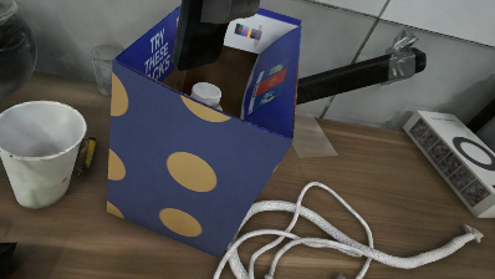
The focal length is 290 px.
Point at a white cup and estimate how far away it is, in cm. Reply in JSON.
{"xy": [25, 146], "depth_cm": 35.8}
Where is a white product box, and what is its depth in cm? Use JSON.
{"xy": [483, 174], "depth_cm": 52.9}
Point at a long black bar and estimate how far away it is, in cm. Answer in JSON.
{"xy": [347, 80], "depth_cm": 58.8}
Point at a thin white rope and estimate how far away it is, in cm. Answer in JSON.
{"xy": [342, 247], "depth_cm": 38.1}
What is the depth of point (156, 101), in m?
0.239
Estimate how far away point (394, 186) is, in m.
0.533
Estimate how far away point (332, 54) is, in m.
0.590
